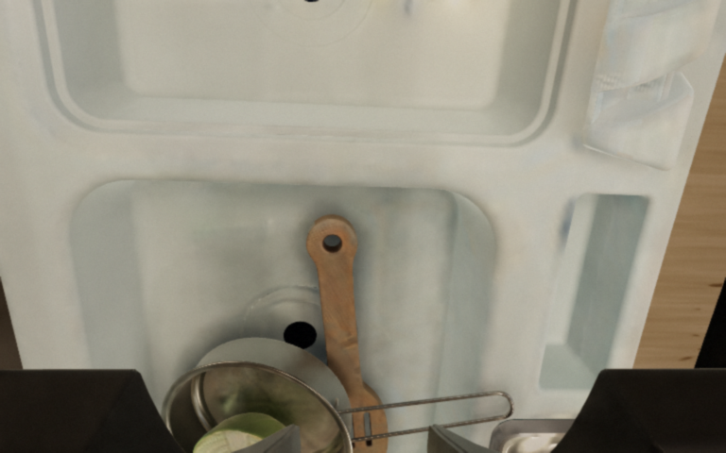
[request] Depth of the brown wooden utensil at pixel (337, 325) from the viewer?
[reply] ~266 mm
[request] I need the actual distance from the brown wooden utensil at pixel (337, 325) to the point at (693, 144), not the on-screen one.
[reply] ~179 mm
[request] How far does the point at (3, 98) lie from the point of view of this shot?
[reply] ~168 mm
[request] Work out how far the point at (654, 28) is from the point at (16, 106).
[reply] ~211 mm
